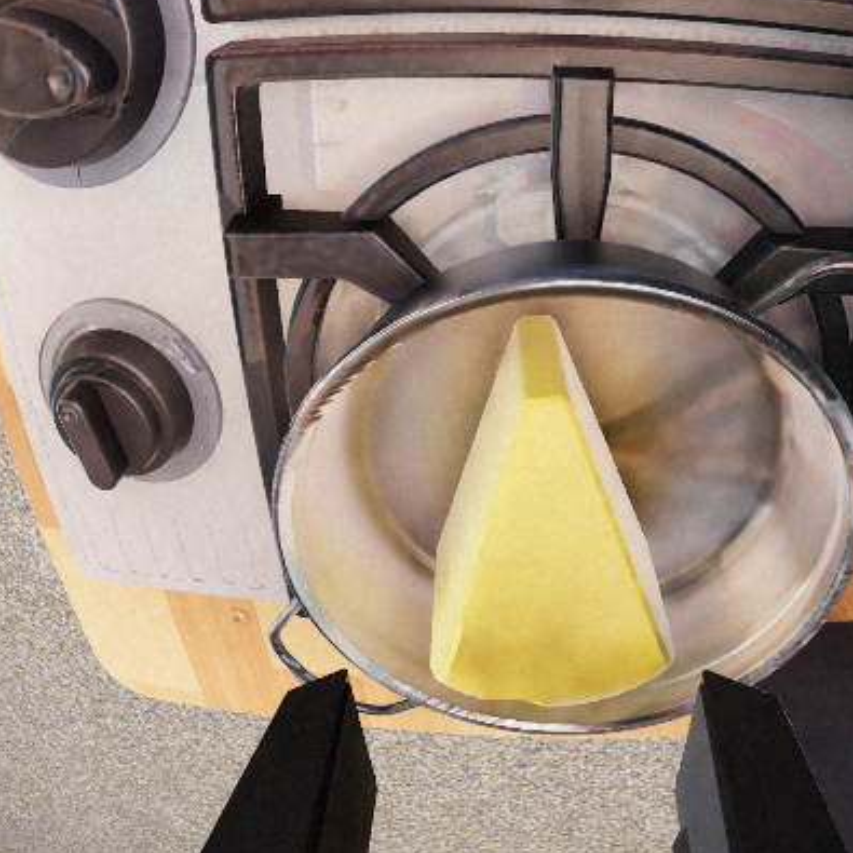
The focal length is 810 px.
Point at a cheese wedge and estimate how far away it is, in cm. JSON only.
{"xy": [517, 534], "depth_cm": 11.4}
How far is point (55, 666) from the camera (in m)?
1.060
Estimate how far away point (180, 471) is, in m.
0.180
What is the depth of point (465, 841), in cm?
123.0
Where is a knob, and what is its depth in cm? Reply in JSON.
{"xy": [113, 420], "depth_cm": 15.8}
